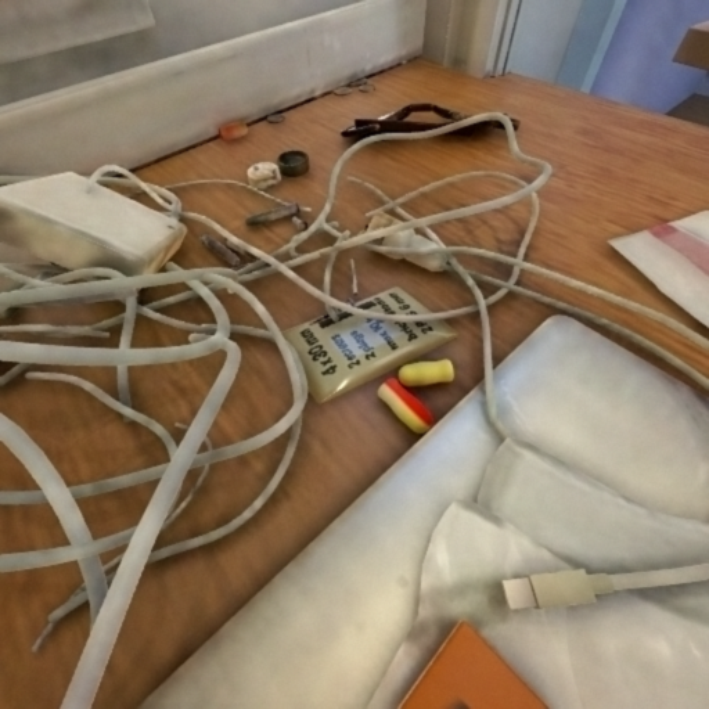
* **point [560, 391] range from camera:** 158 mm.
* **point [477, 315]–the grey wall plug at [274, 215] distance:** 157 mm.
* **camera-nearest of the grey wall plug at [274, 215] and the ear plug at [410, 407]:** The ear plug.
